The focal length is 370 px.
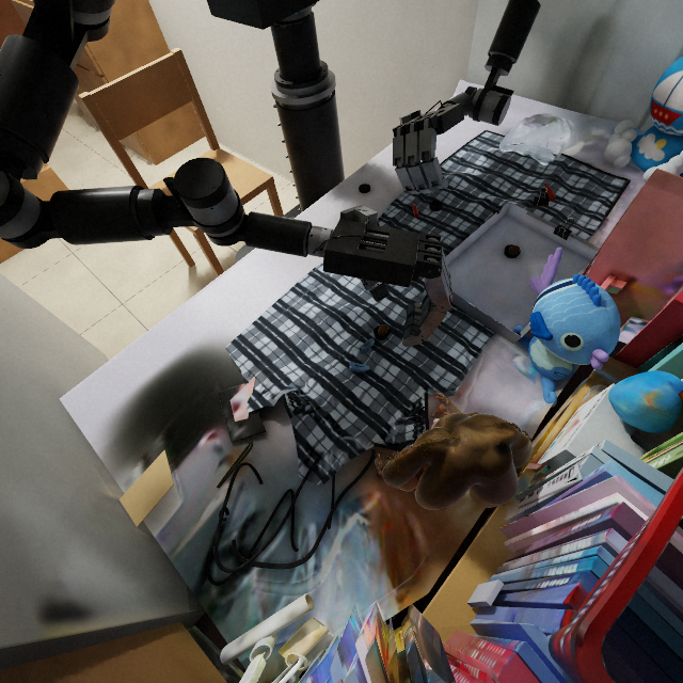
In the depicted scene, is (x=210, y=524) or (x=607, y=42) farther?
(x=607, y=42)

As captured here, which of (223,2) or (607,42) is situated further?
(607,42)

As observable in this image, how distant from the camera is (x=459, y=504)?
570mm

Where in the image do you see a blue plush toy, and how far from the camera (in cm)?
(576, 333), 53.3 cm

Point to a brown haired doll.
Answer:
(451, 465)

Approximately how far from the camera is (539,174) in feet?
3.111

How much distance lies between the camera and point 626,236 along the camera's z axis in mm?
621

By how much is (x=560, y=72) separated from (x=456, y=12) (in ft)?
1.167

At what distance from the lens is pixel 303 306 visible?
783mm

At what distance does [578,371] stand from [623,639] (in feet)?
1.747

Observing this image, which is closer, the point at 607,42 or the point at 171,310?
the point at 607,42

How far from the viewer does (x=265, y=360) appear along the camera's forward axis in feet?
2.408

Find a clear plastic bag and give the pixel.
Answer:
(536,130)

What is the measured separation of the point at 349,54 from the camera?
4.655 ft

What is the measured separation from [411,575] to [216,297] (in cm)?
66.8

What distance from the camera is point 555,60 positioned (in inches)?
39.05

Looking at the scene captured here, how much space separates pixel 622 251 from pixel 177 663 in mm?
867

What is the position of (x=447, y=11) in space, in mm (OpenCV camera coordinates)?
(314, -977, 1091)

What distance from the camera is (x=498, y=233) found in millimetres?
850

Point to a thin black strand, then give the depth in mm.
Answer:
(314, 550), 536 mm

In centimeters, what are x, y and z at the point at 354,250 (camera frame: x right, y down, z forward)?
(1.8, -12.1, 48.8)
